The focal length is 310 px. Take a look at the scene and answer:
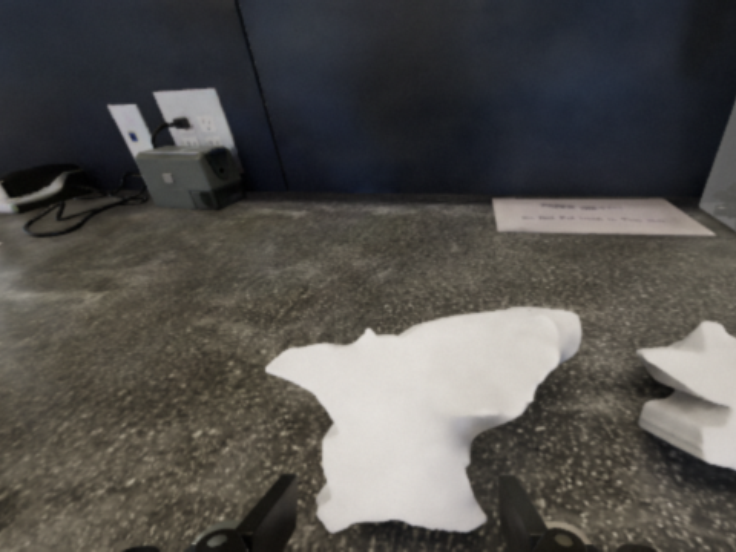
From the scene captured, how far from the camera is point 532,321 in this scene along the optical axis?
0.474 ft

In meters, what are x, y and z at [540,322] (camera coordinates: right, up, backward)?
(0.084, -0.022, -0.139)

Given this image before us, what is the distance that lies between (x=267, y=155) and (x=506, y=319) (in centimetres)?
61.3

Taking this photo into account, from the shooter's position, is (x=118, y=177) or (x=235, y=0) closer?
(x=235, y=0)

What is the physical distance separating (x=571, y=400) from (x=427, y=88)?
48.8 cm

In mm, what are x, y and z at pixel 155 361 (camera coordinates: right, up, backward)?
(-176, -73, -302)

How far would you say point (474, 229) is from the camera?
0.437 metres

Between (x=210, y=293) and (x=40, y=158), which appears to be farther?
(x=40, y=158)

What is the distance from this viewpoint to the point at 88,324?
1.202 feet

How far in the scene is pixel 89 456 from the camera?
0.234 m

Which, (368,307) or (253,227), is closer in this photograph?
(368,307)

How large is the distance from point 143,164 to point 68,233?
0.534ft

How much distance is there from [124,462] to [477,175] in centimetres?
55.5

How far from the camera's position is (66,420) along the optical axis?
263 mm

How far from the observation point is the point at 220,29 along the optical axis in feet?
1.830

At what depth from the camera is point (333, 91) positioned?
0.546 metres

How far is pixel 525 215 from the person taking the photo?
1.475ft
